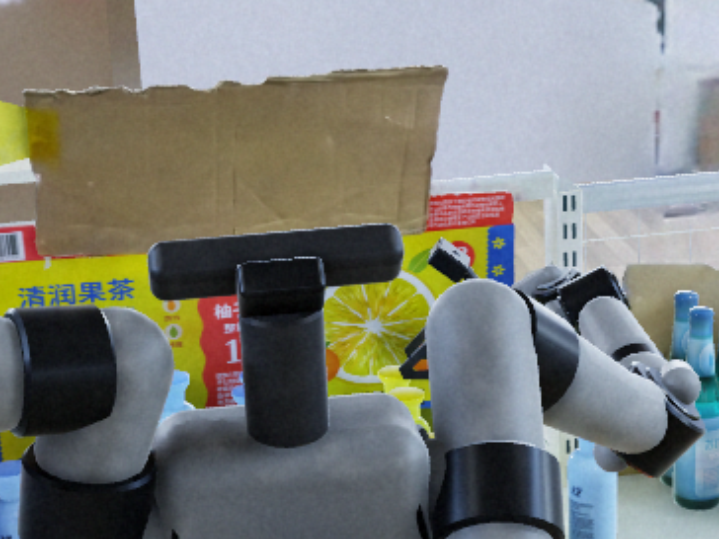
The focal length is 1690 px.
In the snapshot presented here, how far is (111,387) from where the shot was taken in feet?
3.701

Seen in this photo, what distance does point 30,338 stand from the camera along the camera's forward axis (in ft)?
3.643

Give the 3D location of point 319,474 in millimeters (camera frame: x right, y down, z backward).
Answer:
(-28, 144, -1187)

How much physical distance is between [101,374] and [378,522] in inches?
9.03

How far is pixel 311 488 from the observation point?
3.896 ft

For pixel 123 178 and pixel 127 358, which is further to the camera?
pixel 123 178

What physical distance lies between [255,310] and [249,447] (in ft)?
0.328

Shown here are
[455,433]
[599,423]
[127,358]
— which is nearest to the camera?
[127,358]

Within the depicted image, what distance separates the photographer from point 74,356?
3.665 feet

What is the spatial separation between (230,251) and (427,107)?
2.123ft

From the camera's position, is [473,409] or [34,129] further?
[34,129]

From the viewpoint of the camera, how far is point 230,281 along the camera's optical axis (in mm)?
1174

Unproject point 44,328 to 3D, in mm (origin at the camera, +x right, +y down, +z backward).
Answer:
(-209, 39, -1119)

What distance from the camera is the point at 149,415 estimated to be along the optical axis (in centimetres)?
115.6

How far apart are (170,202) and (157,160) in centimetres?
5.8

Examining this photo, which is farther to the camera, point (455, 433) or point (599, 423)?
point (599, 423)

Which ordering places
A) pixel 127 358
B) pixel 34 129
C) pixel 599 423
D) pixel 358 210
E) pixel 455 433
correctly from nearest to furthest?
1. pixel 127 358
2. pixel 455 433
3. pixel 599 423
4. pixel 34 129
5. pixel 358 210

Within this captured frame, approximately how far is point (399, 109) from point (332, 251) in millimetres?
618

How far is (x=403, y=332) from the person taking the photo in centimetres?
194.8

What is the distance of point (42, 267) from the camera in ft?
6.020

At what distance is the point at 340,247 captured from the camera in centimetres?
117.8

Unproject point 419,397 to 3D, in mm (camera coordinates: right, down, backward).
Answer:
(65, 138, -1818)

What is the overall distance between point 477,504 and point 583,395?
185mm
